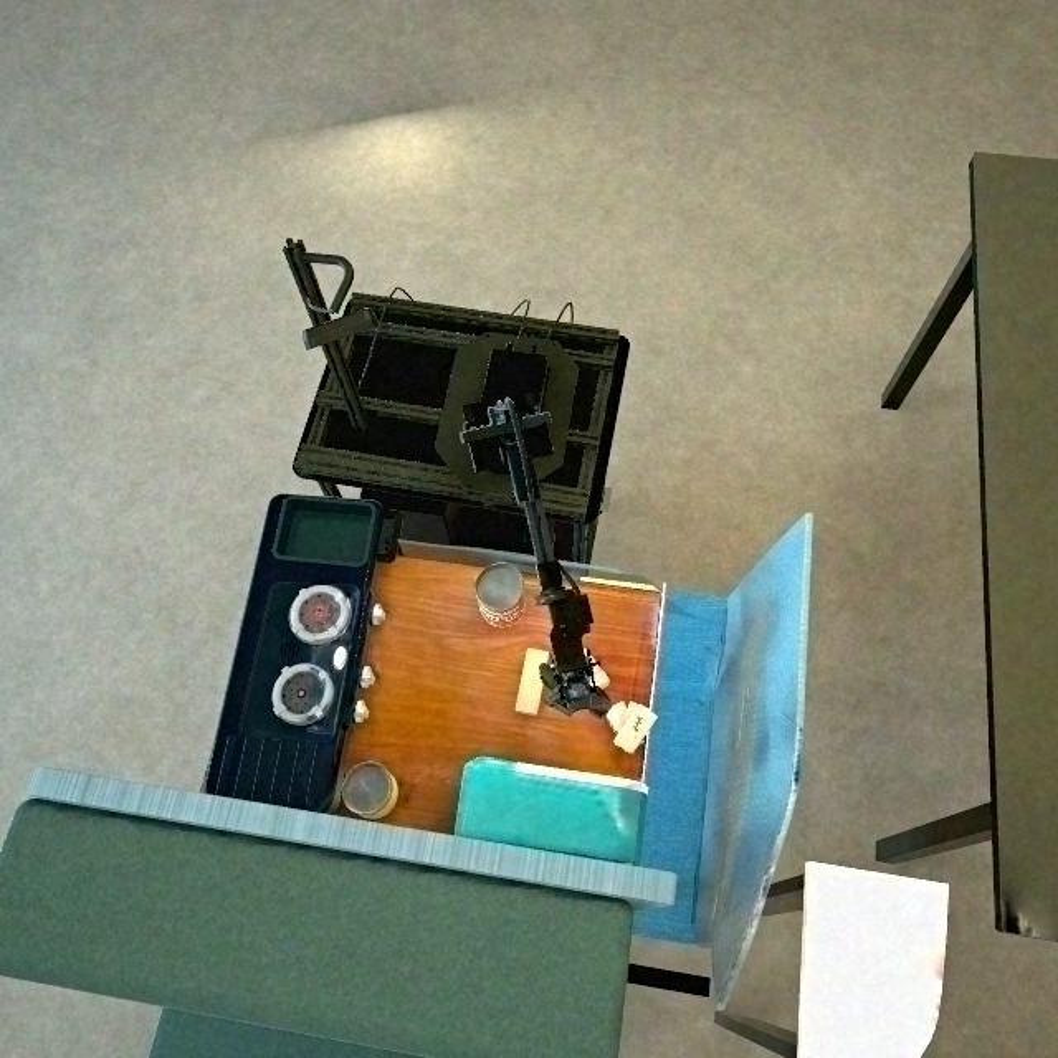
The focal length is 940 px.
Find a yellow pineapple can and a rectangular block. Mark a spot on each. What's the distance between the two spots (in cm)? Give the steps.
Yellow pineapple can: at (372, 779), depth ≈ 122.5 cm
Rectangular block: at (533, 678), depth ≈ 130.7 cm
Gap across the image ≈ 24.0 cm
Depth gap = 130.7 - 122.5 = 8.2 cm
Straight-line distance = sqrt(gap across the image^2 + depth gap^2) = sqrt(24.0^2 + 8.2^2) = 25.4 cm
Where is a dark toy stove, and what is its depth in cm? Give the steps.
Location: (280, 751)
Edges: (238, 635), (366, 664)
Size in the image = sqrt((366 - 238)^2 + (664 - 635)^2) = 131 px
Physical size ≈ 18.5 cm
Depth = focal length * physical size / size in the image = 940 * 18.5 / 131 = 132.7 cm
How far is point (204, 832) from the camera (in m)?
0.97
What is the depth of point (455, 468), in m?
1.44
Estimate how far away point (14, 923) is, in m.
0.93
